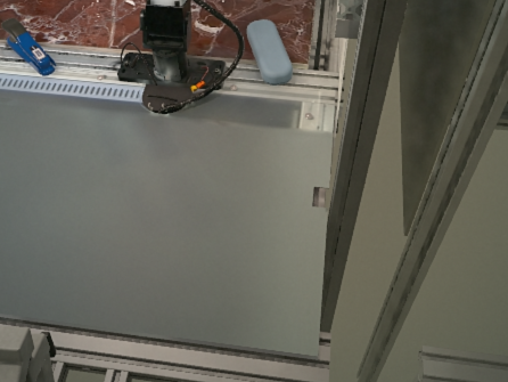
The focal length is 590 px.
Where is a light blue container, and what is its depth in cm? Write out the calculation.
Position in the image: (267, 56)
Edge pixels: (255, 57), (284, 46)
Size in pixels = √((284 - 255)² + (57 - 46)²) = 31 px
Physical size ≈ 6.0 cm
Distance from the camera = focal length × physical size / size in pixels = 590 × 6.0 / 31 = 114.2 cm
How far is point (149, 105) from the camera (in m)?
1.09
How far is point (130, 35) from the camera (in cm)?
121.9
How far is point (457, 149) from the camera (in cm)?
74.4
